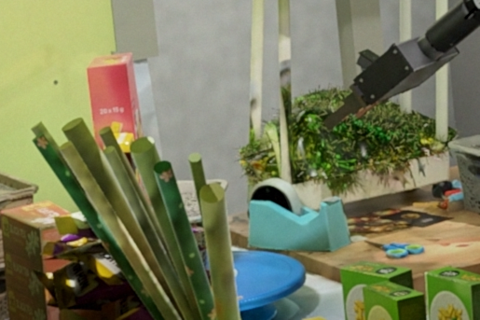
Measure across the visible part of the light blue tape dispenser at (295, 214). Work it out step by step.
True size ≈ 16.0 cm
Edges: (248, 211), (346, 218)
Size in pixels = √((346 − 248)² + (218 − 211)²) = 98 px
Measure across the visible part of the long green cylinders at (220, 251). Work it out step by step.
True size ≈ 2.6 cm
Edges: (208, 253), (232, 250)
Size in pixels = √((232 − 208)² + (253 − 250)²) = 24 px
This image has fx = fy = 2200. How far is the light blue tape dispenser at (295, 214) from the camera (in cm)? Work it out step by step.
Depth = focal length × true size ÷ size in pixels = 2200 × 16.0 ÷ 98 = 359.2 cm
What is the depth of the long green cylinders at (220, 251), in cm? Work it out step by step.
Depth = focal length × true size ÷ size in pixels = 2200 × 2.6 ÷ 24 = 238.3 cm
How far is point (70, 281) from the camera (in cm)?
266.0
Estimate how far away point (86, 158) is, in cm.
249.6
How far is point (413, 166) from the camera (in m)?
3.665
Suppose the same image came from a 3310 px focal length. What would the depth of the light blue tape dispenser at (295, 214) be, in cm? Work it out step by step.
Depth = focal length × true size ÷ size in pixels = 3310 × 16.0 ÷ 98 = 540.4 cm
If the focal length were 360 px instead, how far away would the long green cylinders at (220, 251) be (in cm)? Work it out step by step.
Depth = focal length × true size ÷ size in pixels = 360 × 2.6 ÷ 24 = 39.0 cm
